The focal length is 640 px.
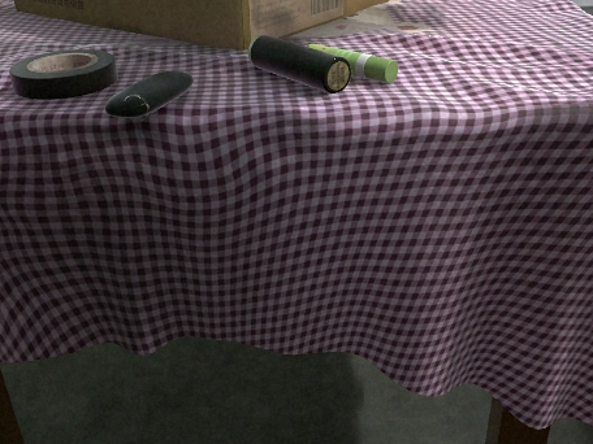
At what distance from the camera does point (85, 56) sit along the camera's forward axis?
0.400 metres

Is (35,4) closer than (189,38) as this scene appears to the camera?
No

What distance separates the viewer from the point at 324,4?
50.1 centimetres

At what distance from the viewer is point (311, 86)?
36.4cm

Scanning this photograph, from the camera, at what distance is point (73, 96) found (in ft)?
1.209

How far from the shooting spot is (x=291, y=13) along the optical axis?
472 mm

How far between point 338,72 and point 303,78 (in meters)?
0.022

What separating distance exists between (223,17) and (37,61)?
0.424 ft

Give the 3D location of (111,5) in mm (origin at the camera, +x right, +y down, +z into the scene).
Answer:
(-151, -177, 508)

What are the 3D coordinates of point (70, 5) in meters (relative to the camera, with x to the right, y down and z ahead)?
(-0.197, -0.189, 0.543)

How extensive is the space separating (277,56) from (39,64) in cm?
15.1

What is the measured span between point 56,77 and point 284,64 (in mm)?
132

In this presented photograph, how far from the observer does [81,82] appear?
1.204 ft

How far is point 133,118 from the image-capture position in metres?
0.329

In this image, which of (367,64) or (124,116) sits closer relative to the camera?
(124,116)

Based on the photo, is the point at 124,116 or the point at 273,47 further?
the point at 273,47

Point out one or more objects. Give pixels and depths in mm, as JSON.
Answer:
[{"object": "black tape roll", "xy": [91, 73], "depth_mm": 369}, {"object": "green tube", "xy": [386, 68], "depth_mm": 363}, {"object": "black case", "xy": [144, 90], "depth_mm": 333}, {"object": "black cosmetic tube", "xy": [254, 52], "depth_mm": 392}]

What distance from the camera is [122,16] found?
0.505 metres
